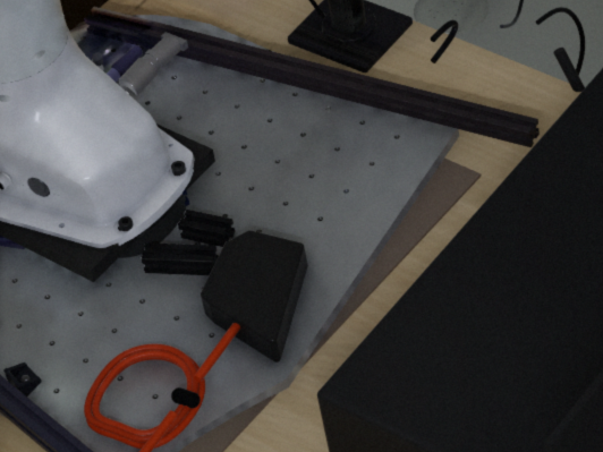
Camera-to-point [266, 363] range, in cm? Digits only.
210
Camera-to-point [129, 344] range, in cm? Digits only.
214
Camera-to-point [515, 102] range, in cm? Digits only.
231
